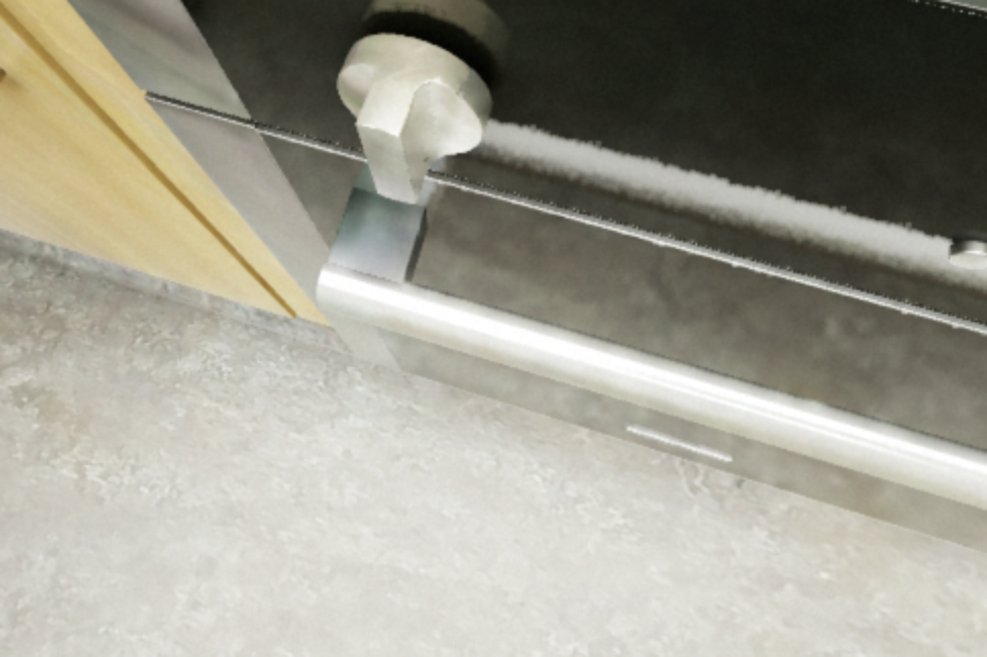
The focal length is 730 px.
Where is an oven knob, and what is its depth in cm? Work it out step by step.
Location: (412, 84)
Edge pixels: (363, 144), (456, 57)
Apparent size = √((456 - 363)² + (144 - 57)²) = 127 px
Actual size ≈ 3.0 cm
Distance = focal length × actual size / apparent size = 730 × 3.0 / 127 = 17.2 cm
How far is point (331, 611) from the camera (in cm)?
74.4
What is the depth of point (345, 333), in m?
0.59
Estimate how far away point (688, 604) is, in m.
0.74
